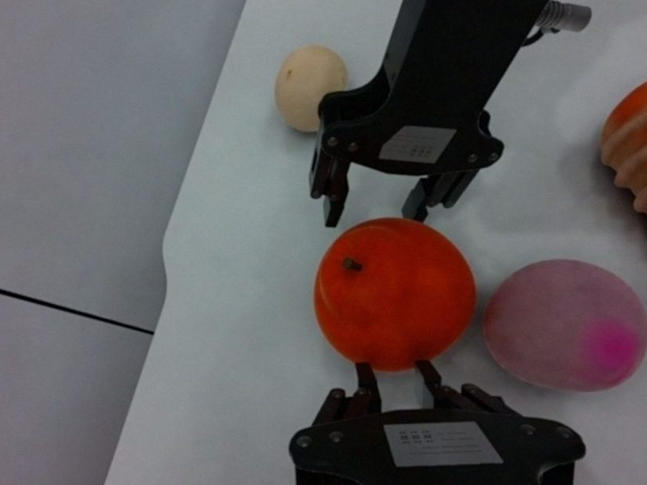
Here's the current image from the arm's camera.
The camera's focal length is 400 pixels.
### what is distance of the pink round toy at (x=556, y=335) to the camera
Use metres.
About 0.168m

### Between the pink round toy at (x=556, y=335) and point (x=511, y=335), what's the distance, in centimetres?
About 1.8cm

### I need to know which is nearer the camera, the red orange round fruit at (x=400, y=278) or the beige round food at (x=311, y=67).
The red orange round fruit

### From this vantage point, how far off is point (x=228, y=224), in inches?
About 12.7in

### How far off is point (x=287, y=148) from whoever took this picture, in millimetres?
About 334mm

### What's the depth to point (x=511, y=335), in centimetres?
About 18.1cm

